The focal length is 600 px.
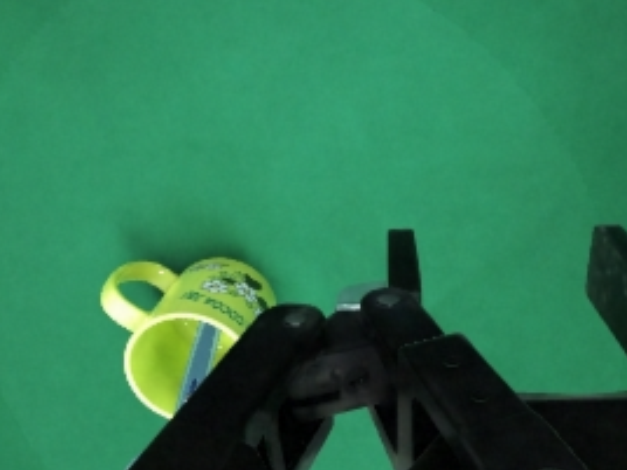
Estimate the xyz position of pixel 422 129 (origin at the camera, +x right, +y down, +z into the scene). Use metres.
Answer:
(0.078, -0.075, 0.421)

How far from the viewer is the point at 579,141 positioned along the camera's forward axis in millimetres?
410

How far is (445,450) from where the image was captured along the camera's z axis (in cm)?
8.3

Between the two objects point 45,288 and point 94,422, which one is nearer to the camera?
point 45,288

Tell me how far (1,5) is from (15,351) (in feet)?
0.893

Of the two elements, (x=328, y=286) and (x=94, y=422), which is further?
(x=94, y=422)

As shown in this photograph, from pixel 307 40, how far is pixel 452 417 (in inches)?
14.40

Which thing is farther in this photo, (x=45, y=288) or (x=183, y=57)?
(x=45, y=288)

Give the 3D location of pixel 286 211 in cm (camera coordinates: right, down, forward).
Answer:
(-1.9, -1.7, 45.5)

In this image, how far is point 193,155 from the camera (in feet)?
1.472

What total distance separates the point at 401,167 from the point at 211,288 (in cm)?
16.0

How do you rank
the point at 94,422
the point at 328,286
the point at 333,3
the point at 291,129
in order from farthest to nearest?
the point at 94,422 > the point at 328,286 > the point at 291,129 > the point at 333,3

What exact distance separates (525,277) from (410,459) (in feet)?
1.256

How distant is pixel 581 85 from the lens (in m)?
0.398

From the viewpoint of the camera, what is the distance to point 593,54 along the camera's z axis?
1.282ft

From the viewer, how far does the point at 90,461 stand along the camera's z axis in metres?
0.562

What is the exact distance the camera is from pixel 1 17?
0.432 m

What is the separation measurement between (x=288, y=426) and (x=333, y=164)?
1.091 ft

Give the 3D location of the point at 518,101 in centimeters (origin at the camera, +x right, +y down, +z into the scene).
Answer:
(14.4, -9.3, 40.7)

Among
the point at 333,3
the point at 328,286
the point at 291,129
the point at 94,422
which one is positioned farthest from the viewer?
the point at 94,422

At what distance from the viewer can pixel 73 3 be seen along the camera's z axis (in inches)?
16.64

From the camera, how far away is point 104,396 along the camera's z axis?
534 mm

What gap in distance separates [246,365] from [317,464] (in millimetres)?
473
